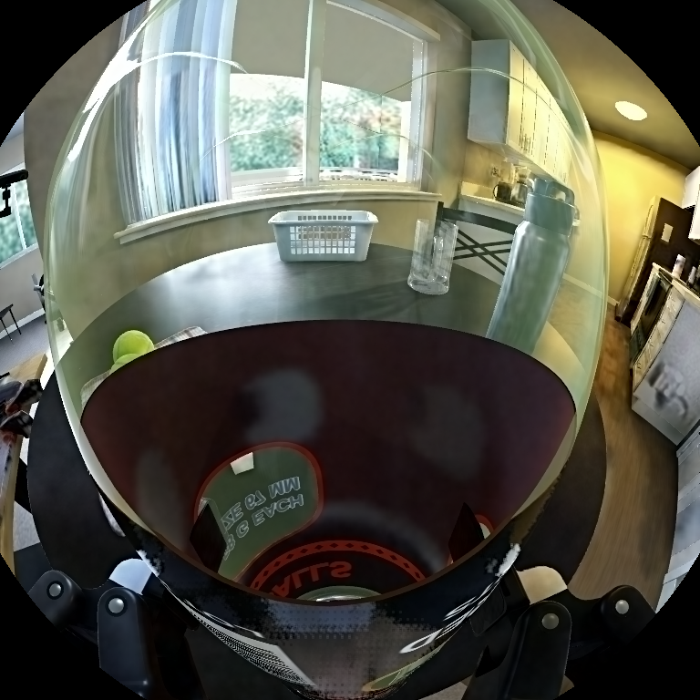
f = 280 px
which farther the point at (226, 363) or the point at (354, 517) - The point at (354, 517).
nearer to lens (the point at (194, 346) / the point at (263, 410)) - The point at (194, 346).
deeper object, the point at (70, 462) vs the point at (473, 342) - The point at (70, 462).
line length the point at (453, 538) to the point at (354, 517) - 4.7 cm.
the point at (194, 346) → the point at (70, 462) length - 36.5 cm.
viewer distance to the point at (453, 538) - 6.8 cm.
